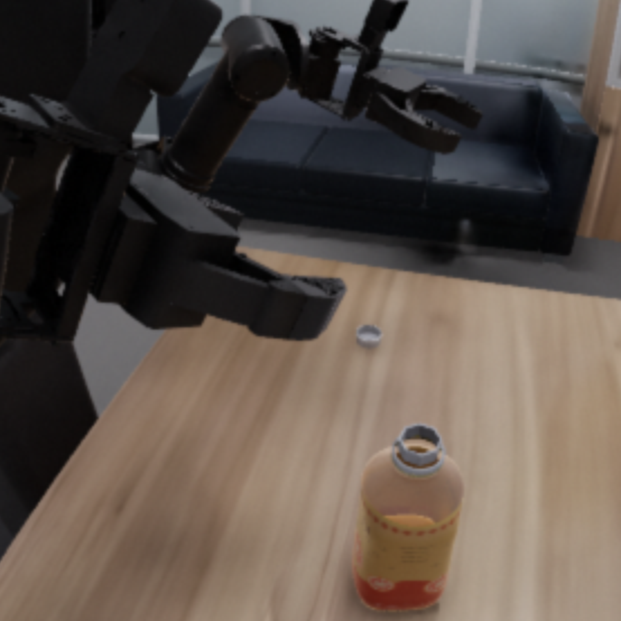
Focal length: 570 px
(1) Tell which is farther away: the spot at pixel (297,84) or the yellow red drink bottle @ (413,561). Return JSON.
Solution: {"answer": "spot at pixel (297,84)"}
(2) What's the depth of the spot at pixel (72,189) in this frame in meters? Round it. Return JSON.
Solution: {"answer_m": 0.26}
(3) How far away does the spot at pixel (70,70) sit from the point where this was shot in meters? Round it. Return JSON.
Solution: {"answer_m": 0.48}
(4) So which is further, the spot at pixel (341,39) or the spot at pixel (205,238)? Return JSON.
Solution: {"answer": "spot at pixel (341,39)"}
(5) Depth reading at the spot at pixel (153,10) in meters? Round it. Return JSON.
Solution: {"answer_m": 0.21}
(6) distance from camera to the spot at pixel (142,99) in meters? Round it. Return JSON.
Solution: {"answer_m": 0.22}
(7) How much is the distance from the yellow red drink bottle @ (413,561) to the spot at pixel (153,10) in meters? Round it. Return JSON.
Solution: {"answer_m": 0.35}
